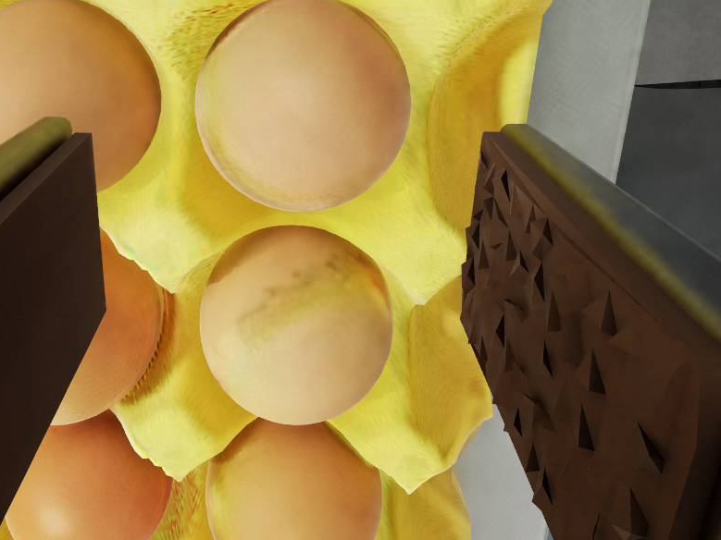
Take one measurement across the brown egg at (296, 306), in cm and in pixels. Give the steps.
Actual span ~ 4.1 cm
Opposite edges: (296, 225), (296, 425)
Span in pixels = 425 - 225 = 200 px
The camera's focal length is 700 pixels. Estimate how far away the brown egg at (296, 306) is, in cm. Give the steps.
Distance = focal length * actual span / span in pixels = 700 * 4.1 / 200 = 14.3 cm
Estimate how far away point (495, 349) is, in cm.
7.4
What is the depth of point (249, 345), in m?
0.139
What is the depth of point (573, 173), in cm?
6.5
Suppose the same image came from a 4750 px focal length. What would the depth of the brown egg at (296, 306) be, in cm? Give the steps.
Distance = focal length * actual span / span in pixels = 4750 * 4.1 / 200 = 97.4 cm
